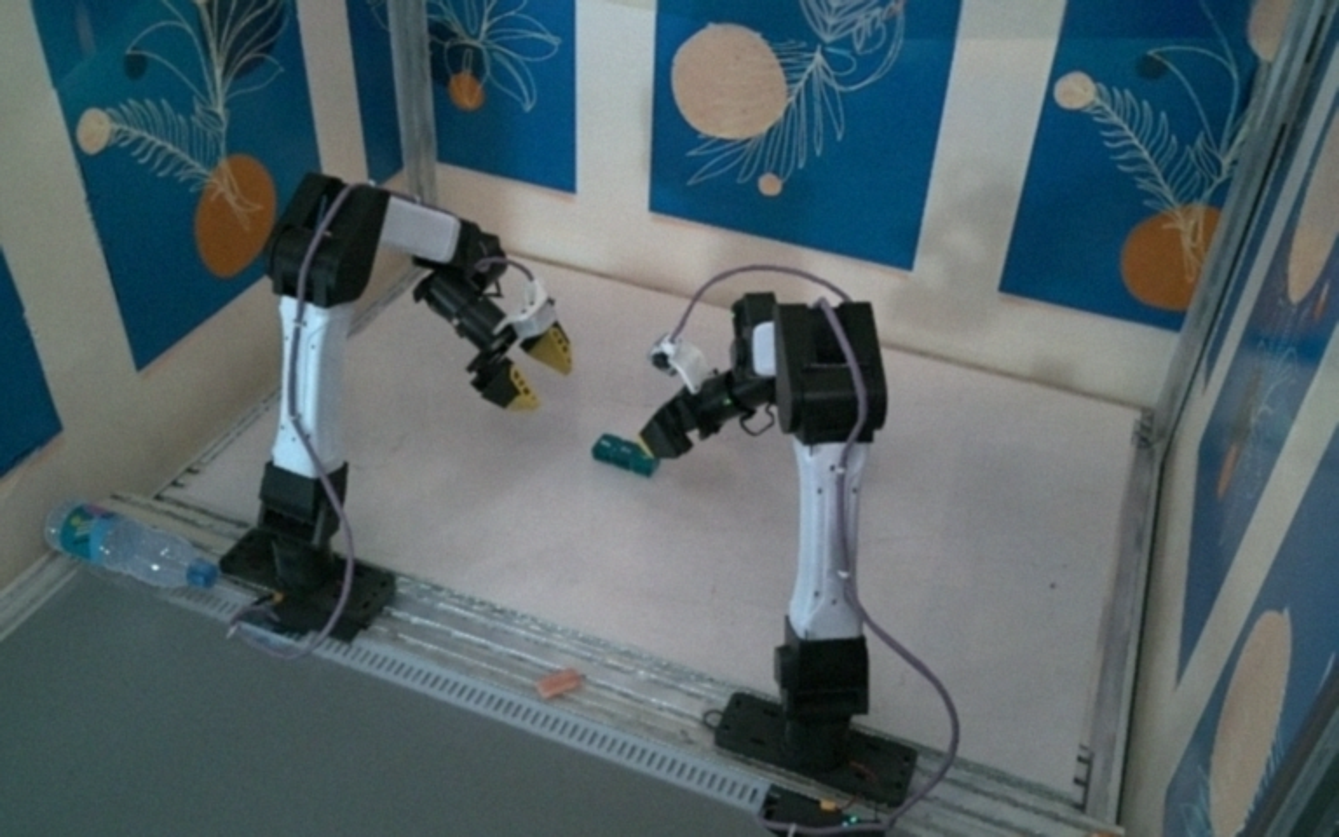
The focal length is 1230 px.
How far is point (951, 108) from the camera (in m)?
1.642
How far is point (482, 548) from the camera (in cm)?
149.3
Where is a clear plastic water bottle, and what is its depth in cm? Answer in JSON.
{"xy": [138, 557], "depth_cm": 138.0}
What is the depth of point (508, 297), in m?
1.947
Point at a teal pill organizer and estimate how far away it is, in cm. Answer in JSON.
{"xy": [600, 452], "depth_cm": 160.4}
